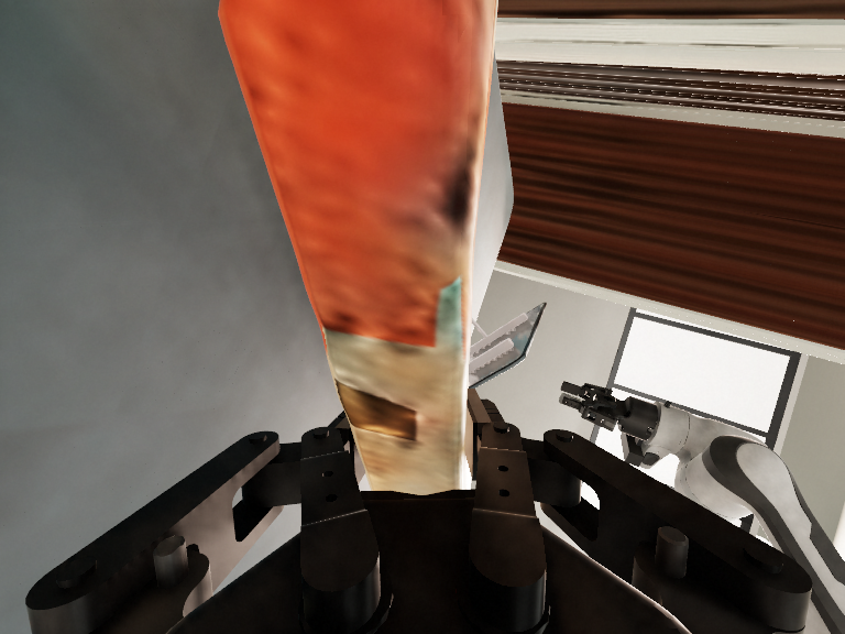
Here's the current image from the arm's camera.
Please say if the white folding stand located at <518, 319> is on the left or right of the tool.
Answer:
right
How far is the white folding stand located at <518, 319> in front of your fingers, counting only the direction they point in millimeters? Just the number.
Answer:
414
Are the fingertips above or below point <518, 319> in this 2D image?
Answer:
below
